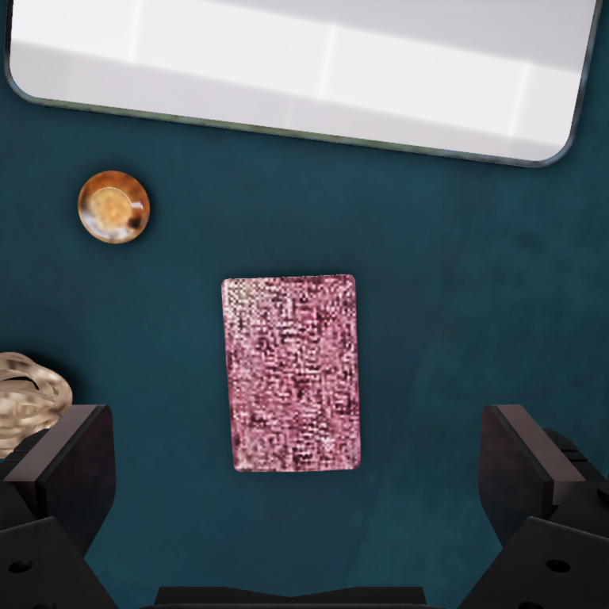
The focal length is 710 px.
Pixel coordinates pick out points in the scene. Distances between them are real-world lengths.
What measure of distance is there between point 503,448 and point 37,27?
9.74 inches

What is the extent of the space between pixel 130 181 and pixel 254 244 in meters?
0.057

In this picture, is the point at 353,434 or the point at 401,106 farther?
the point at 353,434

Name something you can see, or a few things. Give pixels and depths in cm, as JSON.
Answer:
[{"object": "playing card", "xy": [304, 423], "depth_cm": 31.1}, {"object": "glossy amber-brown disc", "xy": [112, 202], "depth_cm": 28.9}]

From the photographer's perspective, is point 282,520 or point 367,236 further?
point 282,520

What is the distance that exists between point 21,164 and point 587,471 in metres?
0.258

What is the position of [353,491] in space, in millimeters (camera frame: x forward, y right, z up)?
(320, 22, -84)

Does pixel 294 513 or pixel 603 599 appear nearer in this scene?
pixel 603 599

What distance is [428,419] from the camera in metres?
0.312

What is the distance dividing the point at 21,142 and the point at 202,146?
0.076 metres

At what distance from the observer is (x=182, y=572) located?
332 mm

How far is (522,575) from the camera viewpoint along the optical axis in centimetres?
7.4

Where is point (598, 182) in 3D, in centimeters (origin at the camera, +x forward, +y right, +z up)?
(28.9, 12.0, 5.0)

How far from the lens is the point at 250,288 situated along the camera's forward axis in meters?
0.301

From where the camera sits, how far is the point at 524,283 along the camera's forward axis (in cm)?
29.9

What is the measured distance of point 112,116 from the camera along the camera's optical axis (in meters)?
0.292

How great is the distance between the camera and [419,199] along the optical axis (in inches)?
11.55

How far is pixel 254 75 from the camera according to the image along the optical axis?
281 millimetres
